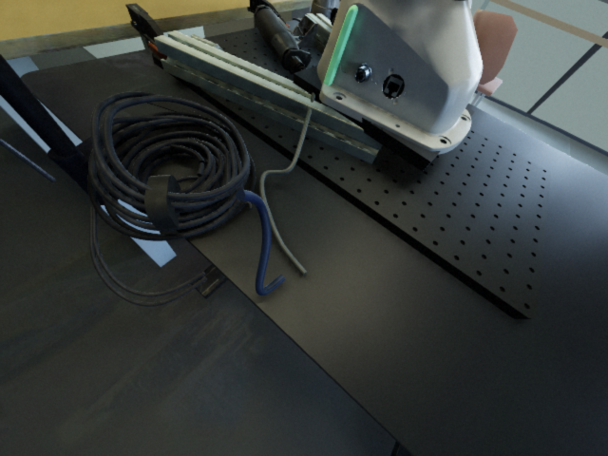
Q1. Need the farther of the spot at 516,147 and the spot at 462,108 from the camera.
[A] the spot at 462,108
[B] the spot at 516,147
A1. [B]

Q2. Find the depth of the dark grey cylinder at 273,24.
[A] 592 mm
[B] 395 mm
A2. [B]

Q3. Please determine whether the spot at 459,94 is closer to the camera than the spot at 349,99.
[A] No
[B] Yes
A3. [B]

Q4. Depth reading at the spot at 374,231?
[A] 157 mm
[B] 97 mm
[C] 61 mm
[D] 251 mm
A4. [D]

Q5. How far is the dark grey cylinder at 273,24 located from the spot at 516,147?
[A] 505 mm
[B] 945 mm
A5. [A]

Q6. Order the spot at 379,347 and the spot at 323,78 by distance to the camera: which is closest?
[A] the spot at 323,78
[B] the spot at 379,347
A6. [B]

